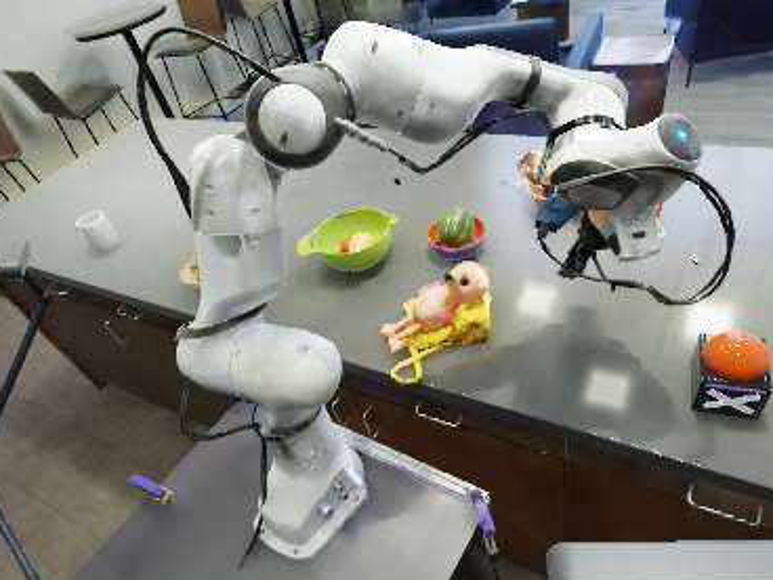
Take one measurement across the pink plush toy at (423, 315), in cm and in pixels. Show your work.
Real span: about 23.9 cm
Opposite edges: (389, 346), (482, 266)
Apparent span = sqrt((482 - 389)^2 + (346 - 266)^2) = 123 px
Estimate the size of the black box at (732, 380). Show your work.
Real span: about 13.4 cm
Opposite edges: (732, 330), (732, 415)
Apparent span = 415 - 330 = 85 px
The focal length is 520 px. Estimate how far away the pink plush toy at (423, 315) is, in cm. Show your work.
Depth = focal length * real span / apparent span = 520 * 23.9 / 123 = 101.0 cm
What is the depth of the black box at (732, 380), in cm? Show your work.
Depth = focal length * real span / apparent span = 520 * 13.4 / 85 = 82.0 cm
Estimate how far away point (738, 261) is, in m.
1.039
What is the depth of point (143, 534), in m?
0.966
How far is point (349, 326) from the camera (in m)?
1.139
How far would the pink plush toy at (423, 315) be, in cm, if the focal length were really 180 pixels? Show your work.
Depth = focal length * real span / apparent span = 180 * 23.9 / 123 = 35.0 cm
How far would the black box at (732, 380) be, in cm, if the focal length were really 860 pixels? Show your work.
Depth = focal length * real span / apparent span = 860 * 13.4 / 85 = 135.6 cm
